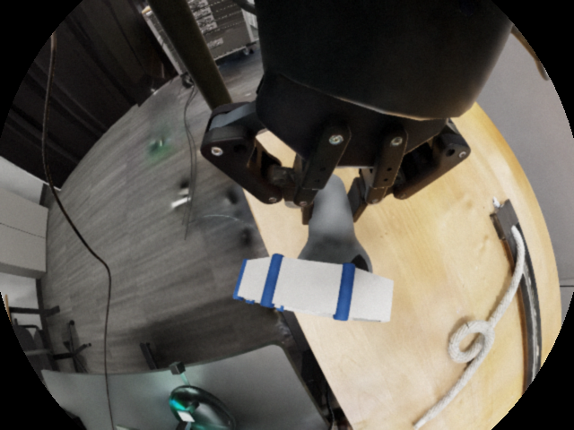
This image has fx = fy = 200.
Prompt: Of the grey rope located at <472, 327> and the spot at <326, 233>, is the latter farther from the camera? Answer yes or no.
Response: no

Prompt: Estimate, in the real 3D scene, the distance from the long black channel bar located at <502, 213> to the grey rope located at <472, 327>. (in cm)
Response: about 20.2 cm

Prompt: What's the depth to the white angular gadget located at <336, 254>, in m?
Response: about 0.120 m

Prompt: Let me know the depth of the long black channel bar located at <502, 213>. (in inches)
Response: about 8.3 in

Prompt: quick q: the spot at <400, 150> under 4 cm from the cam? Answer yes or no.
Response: no

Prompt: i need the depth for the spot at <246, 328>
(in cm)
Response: about 90.5 cm

